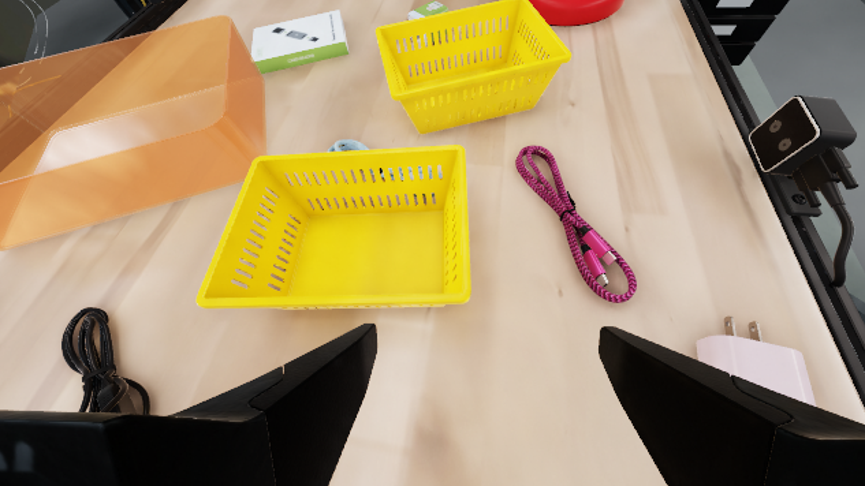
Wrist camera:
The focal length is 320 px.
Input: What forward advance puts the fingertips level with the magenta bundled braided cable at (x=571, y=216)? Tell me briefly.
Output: About 5.6in along the axis.
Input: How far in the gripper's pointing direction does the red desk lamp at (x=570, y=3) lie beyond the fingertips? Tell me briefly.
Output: 12.5in.
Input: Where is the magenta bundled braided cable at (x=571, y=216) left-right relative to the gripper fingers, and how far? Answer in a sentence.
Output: That's 2.9in right.
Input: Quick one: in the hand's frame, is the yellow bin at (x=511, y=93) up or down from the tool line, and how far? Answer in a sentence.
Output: Move the gripper 4.9in up.
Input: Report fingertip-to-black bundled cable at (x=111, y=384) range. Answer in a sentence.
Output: That's about 9.7in.
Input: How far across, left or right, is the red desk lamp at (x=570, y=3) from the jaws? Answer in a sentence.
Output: That's 4.5in right.
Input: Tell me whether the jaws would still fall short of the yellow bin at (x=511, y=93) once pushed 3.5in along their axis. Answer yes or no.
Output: Yes.
